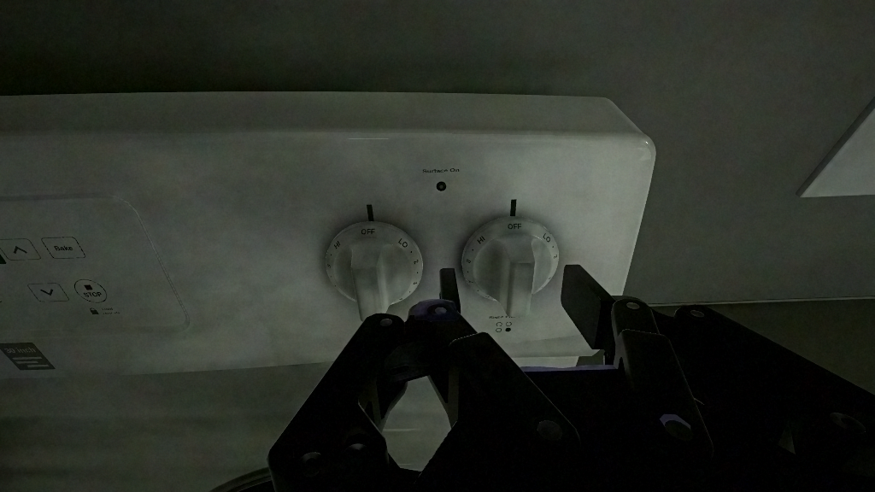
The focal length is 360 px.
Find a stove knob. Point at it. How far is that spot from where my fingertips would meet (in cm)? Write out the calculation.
Where the fingertips would meet: pixel (507, 281), depth: about 17.2 cm
Stove knob: pixel (355, 259), depth: about 16.8 cm
Ahead = object depth - fingertip depth = 16.8 - 17.2 = -0.4 cm
Right of the fingertips: about -7.3 cm
Down from the fingertips: about -1.1 cm
Distance = sqrt(ahead^2 + right^2 + down^2) = sqrt((-0.4)^2 + (-7.3)^2 + (-1.1)^2) = 7.4 cm
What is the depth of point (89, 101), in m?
0.195
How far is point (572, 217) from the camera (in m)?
0.187
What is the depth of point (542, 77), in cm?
23.6
